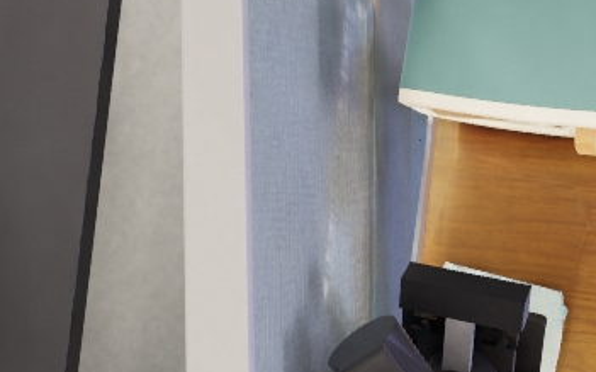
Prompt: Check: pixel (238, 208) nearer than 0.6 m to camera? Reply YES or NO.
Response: NO

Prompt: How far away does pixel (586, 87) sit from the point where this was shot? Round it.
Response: 0.90 m.

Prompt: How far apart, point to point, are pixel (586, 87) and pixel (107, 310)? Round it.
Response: About 1.14 m.

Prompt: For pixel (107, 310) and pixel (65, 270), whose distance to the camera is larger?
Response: Pixel (107, 310) sits farther back.

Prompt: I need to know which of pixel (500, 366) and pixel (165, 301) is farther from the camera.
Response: That's pixel (165, 301).

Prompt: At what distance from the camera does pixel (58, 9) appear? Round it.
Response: Its depth is about 1.13 m.

